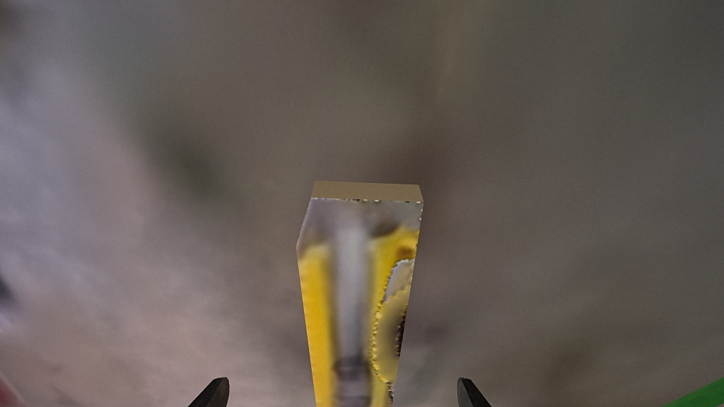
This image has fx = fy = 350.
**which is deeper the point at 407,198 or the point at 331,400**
The point at 331,400

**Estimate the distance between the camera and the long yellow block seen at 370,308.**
Approx. 4.8 inches

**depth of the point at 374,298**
Approx. 4.7 inches

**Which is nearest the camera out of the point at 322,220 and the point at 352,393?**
The point at 322,220

